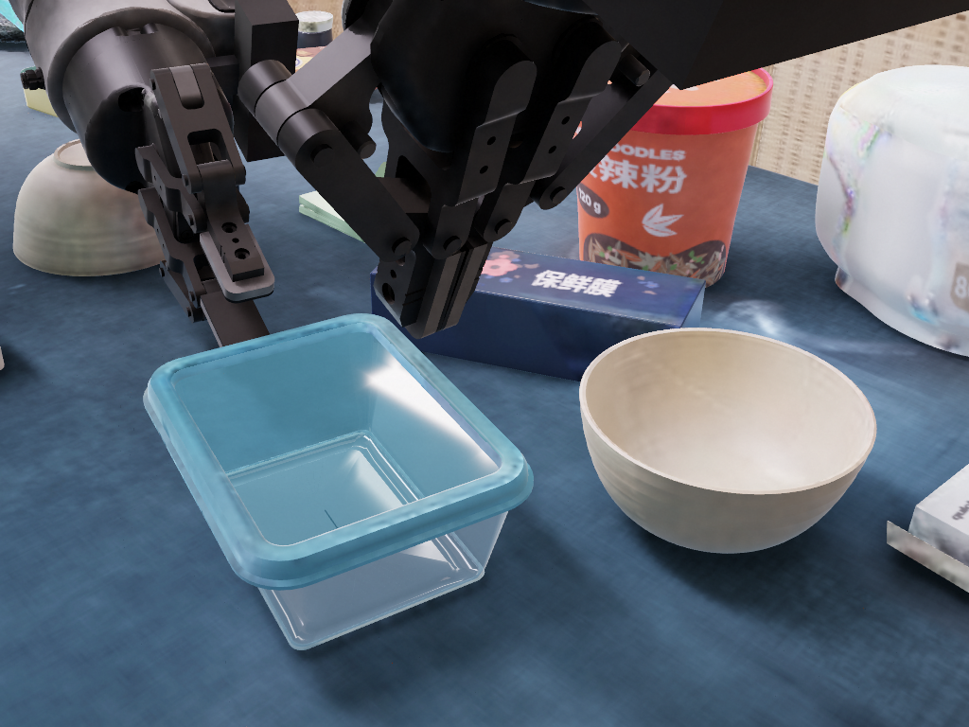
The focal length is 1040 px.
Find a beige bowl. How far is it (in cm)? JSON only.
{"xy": [699, 451], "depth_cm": 46.9}
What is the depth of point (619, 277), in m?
0.54
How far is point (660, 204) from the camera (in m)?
0.57
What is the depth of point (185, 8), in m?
0.53
